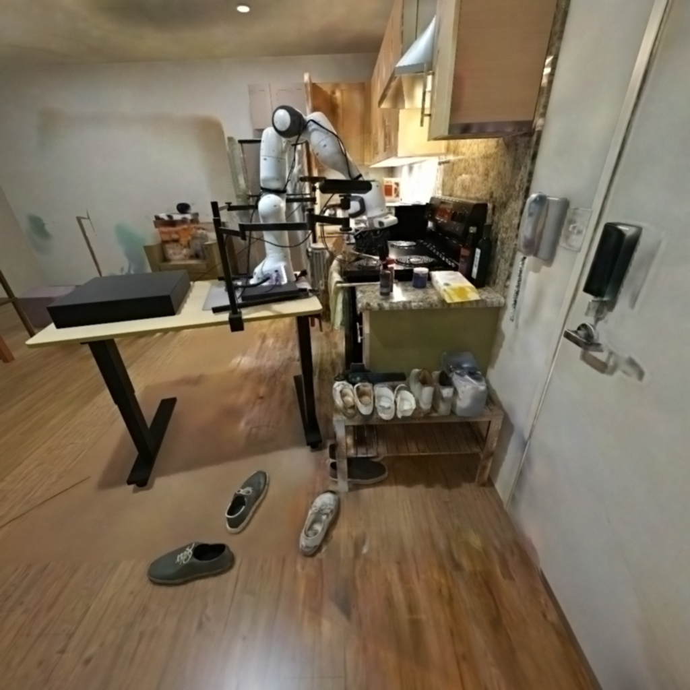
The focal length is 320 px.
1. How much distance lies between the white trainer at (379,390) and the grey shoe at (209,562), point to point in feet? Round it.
Approximately 3 ft
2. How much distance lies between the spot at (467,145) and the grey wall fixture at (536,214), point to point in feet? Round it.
Approximately 3 ft
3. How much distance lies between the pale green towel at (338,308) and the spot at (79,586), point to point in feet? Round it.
Approximately 5 ft
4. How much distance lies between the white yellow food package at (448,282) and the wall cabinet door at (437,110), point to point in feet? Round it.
Approximately 2 ft
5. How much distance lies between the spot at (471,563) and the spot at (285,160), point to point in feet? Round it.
Approximately 6 ft
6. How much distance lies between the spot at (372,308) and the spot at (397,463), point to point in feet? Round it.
Approximately 3 ft
